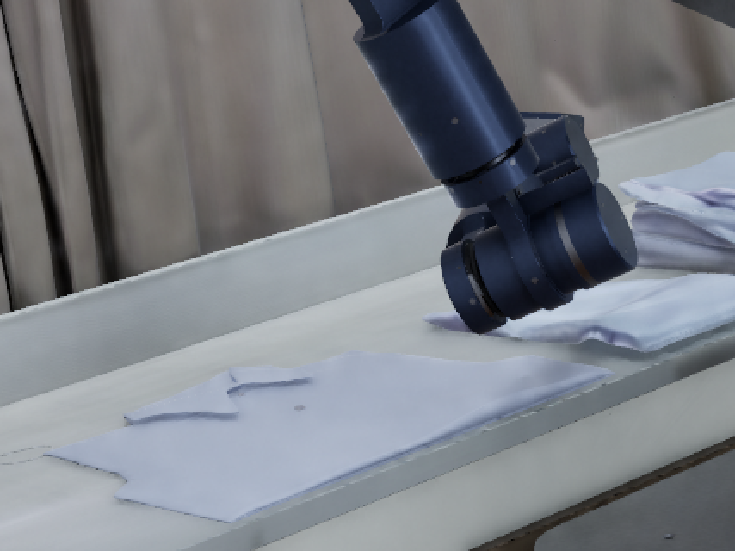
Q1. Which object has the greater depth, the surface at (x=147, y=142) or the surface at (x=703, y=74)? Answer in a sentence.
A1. The more distant is the surface at (x=703, y=74).

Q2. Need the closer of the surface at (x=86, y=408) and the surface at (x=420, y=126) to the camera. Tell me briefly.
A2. Should be the surface at (x=420, y=126).

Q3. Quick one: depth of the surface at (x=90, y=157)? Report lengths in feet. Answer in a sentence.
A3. The camera is 8.7 feet from the surface at (x=90, y=157).

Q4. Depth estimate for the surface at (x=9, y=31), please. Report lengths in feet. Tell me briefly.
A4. Estimated at 8.3 feet.

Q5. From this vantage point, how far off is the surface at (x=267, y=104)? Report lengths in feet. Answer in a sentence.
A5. It's about 8.9 feet away.

